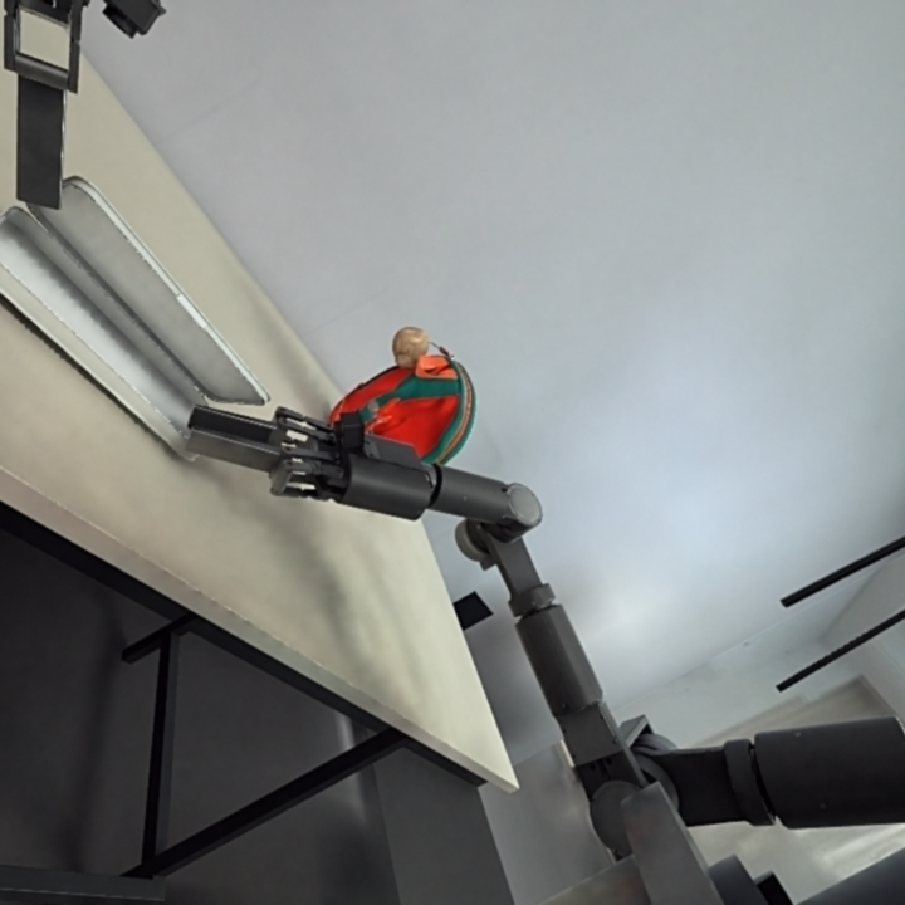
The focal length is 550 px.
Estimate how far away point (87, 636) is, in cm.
124.7
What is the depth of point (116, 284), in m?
0.434
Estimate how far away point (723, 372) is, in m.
1.647
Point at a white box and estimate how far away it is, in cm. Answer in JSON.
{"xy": [122, 336], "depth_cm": 45.5}
